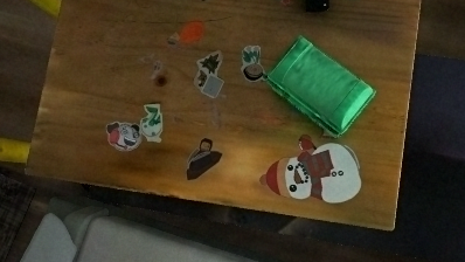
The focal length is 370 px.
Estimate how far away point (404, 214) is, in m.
1.06
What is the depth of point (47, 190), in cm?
159.1
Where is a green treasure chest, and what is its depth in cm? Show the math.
Position in the image: (307, 74)
Edges: (281, 57), (357, 115)
Size in the image = √((357 - 281)² + (115 - 57)²) = 96 px
True size ≈ 13.0 cm
Distance from the camera = focal length × true size / size in the image = 370 × 13.0 / 96 = 50.1 cm
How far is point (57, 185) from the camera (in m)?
1.59
